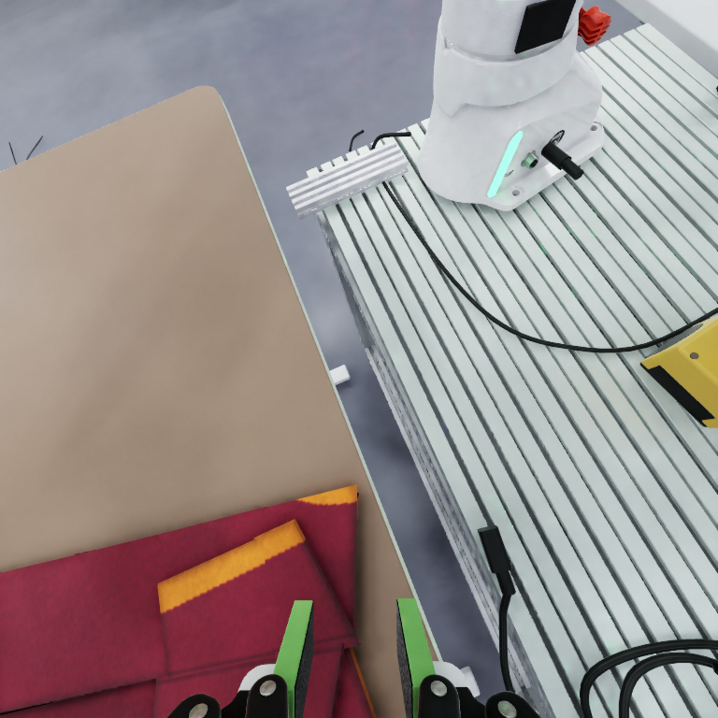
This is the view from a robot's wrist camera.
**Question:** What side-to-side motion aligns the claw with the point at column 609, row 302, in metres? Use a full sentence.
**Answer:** The arm's lateral step to align the jaws with the point at column 609, row 302 is 0.278 m right.

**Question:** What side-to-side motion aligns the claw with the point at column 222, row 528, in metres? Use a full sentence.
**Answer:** The arm's lateral step to align the jaws with the point at column 222, row 528 is 0.090 m left.

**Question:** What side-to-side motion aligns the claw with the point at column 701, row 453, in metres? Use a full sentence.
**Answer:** The arm's lateral step to align the jaws with the point at column 701, row 453 is 0.324 m right.

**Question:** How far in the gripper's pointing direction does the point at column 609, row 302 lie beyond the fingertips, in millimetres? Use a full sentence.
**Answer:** Depth-wise, along the approach, the point at column 609, row 302 lies in front of the fingers by 191 mm.

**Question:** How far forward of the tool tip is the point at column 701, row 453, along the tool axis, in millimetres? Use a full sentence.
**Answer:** Moving straight along its axis, the tool tip reaches the level of the point at column 701, row 453 after 152 mm.

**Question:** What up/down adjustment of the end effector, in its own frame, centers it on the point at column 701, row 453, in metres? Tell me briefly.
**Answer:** Move 0.042 m up.

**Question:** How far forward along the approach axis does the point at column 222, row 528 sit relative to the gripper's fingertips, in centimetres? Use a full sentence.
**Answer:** Along the gripper's pointing direction, the point at column 222, row 528 lies ahead of the fingertips by 6.9 cm.

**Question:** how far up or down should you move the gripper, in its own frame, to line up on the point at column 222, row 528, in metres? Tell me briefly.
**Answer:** Go 0.011 m up.

